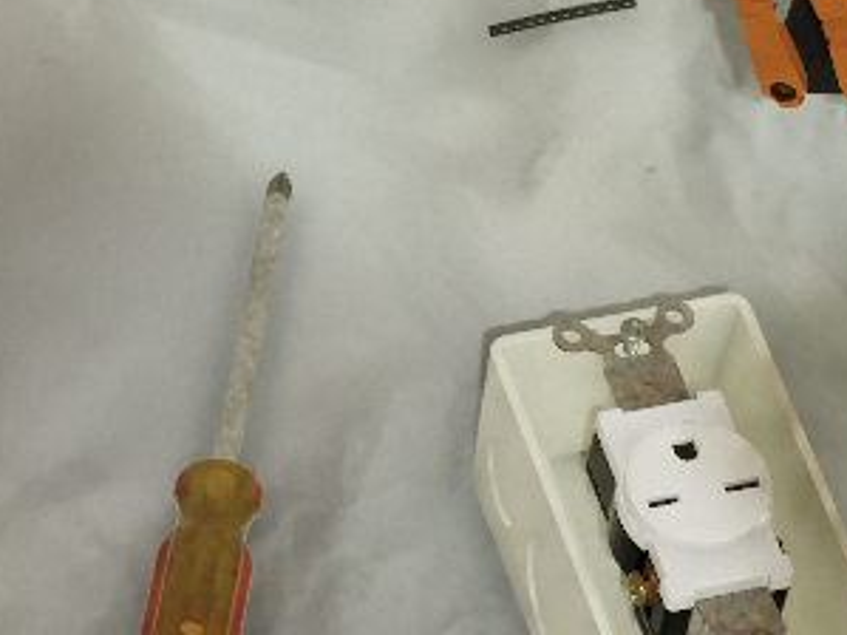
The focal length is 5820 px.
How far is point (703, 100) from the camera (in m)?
1.39
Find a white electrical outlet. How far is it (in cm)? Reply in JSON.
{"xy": [652, 491], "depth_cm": 124.4}
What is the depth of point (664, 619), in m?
1.24
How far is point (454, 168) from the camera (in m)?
1.36
